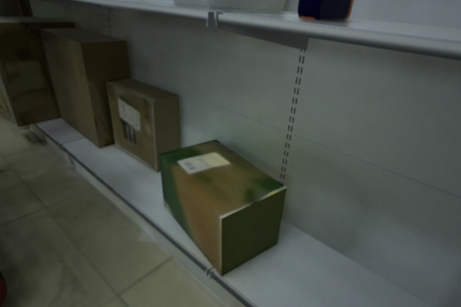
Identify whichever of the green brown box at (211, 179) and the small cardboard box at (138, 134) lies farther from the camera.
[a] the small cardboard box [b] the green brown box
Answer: a
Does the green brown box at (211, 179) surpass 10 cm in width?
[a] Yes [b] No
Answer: a
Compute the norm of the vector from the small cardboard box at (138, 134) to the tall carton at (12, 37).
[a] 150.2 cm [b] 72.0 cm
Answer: b
